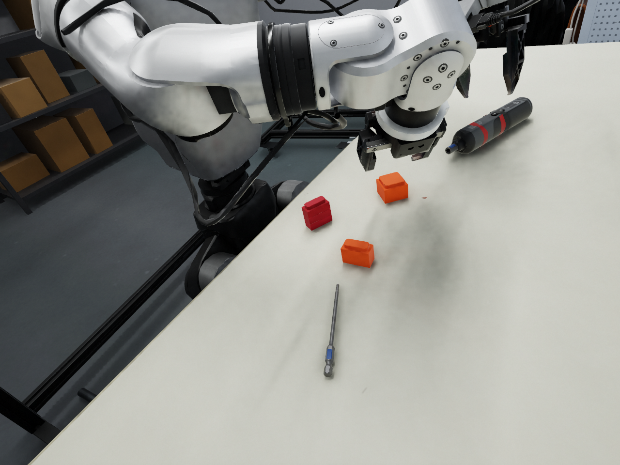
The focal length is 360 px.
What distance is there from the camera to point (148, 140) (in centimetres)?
52.6

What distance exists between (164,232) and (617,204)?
1907mm

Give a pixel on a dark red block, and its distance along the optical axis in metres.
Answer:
[317, 214], 0.442 metres

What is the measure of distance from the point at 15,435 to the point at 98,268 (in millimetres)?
794

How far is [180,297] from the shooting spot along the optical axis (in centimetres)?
152.9

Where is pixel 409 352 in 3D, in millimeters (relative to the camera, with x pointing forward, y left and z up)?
(300, -82, -99)

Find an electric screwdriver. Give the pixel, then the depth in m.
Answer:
[516, 114], 0.543 m

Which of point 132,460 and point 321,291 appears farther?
point 321,291

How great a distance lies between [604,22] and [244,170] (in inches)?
66.11

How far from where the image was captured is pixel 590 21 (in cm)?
145.7

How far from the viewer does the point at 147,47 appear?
0.250m

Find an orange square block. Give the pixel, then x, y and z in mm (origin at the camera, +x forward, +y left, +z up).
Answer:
(394, 184), at (454, -106, 60)

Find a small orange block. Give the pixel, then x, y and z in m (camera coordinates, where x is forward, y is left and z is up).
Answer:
(357,253), at (0.376, -0.049, -0.022)

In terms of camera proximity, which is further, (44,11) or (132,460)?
(44,11)

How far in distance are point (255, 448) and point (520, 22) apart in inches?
21.08

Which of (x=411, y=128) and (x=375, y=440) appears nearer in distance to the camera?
(x=375, y=440)

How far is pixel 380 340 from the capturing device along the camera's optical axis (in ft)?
1.027

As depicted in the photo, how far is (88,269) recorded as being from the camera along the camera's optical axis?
1805 mm

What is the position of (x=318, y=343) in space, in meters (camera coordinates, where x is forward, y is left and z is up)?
(0.322, -0.008, -0.099)

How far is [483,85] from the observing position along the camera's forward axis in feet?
2.347

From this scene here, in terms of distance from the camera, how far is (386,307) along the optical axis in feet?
1.114
